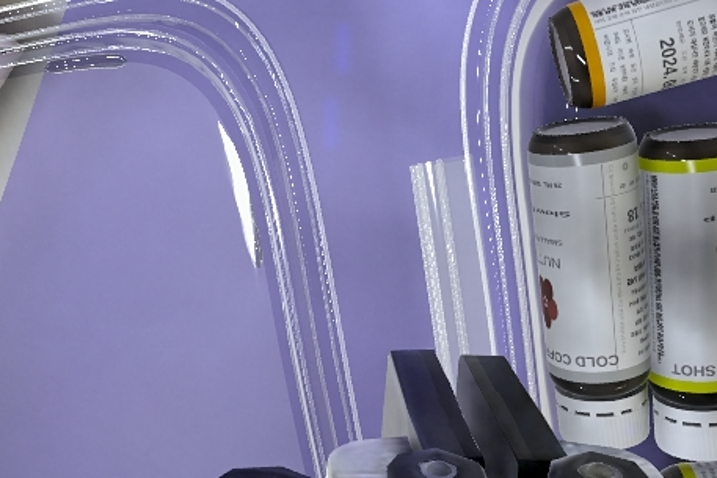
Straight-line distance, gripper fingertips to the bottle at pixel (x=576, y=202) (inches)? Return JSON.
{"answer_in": 3.5}
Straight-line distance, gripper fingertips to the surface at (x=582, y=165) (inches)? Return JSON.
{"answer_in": 3.6}
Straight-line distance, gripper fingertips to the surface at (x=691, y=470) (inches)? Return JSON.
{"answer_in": 5.0}
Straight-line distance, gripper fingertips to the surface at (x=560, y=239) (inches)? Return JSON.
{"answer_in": 3.5}
